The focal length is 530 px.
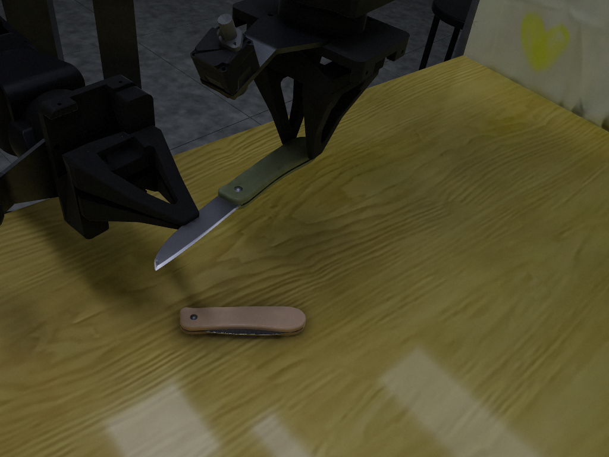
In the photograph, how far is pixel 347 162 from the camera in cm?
62.0

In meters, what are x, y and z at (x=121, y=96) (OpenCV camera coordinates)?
(-0.120, -0.087, 0.350)

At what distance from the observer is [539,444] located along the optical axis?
0.390 meters

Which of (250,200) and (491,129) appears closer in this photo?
(250,200)

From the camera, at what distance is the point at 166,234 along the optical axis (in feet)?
1.635

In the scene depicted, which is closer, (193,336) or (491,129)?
(193,336)

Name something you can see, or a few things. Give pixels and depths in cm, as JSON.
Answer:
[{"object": "pink folding knife", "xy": [245, 318], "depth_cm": 42.7}]

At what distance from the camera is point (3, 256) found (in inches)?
17.94

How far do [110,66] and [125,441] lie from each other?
1.597ft

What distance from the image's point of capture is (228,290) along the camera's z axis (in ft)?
1.506

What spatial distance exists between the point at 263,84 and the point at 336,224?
208mm

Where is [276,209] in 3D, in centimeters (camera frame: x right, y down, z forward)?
(-2.9, -1.9, 54.3)

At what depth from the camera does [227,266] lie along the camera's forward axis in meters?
0.479

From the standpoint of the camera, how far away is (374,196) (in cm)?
58.0

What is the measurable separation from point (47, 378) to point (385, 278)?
11.31 inches

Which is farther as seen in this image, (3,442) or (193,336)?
(193,336)

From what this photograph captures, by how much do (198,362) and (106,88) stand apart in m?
0.207

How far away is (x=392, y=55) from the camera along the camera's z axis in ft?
1.123
